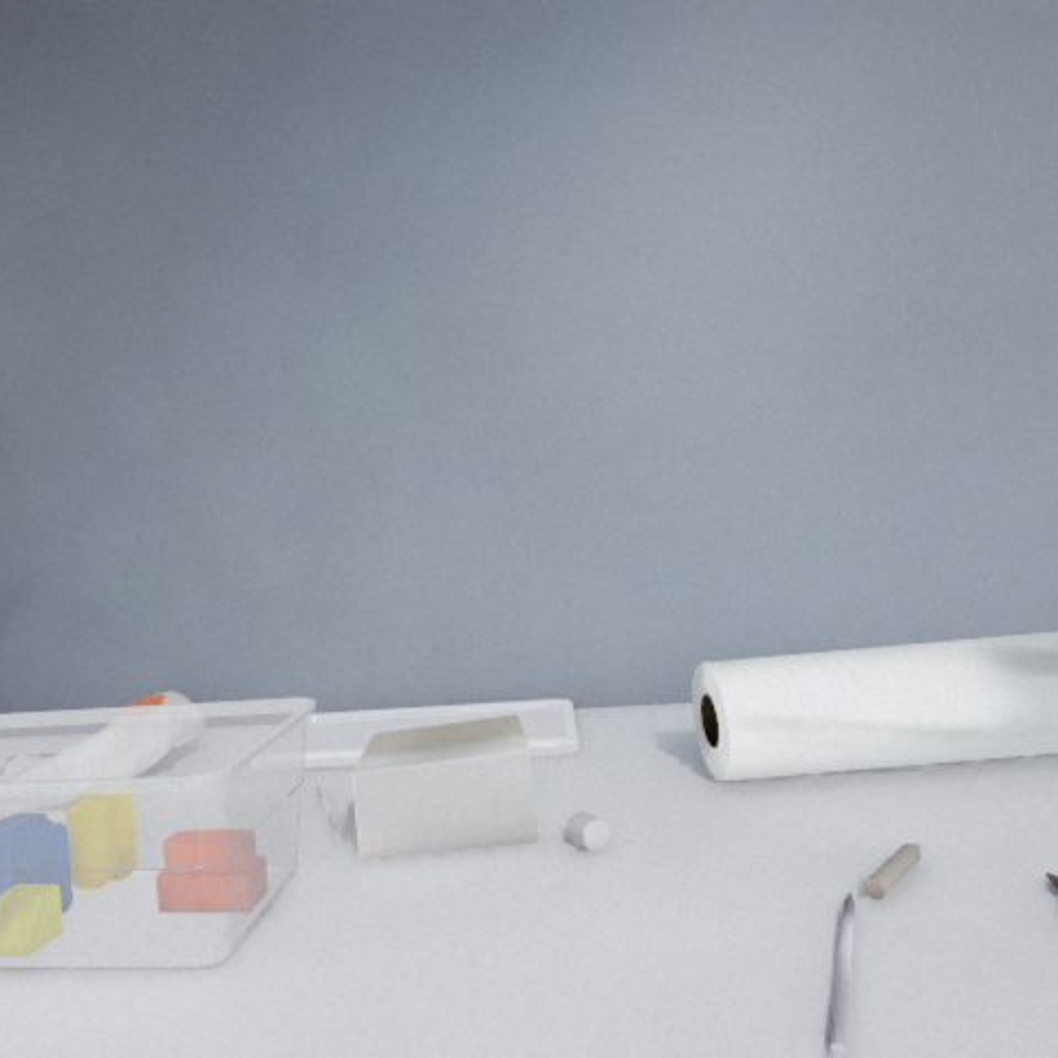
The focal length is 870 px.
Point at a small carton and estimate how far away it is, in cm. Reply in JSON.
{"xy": [481, 768], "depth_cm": 63.1}
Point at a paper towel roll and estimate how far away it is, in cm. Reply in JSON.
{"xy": [829, 699], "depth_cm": 69.1}
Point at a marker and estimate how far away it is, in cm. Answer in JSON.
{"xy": [898, 869], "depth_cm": 51.1}
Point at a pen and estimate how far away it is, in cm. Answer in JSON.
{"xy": [840, 1030], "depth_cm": 37.2}
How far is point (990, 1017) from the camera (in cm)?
38.0
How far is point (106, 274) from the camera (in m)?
1.149
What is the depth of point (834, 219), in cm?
98.7
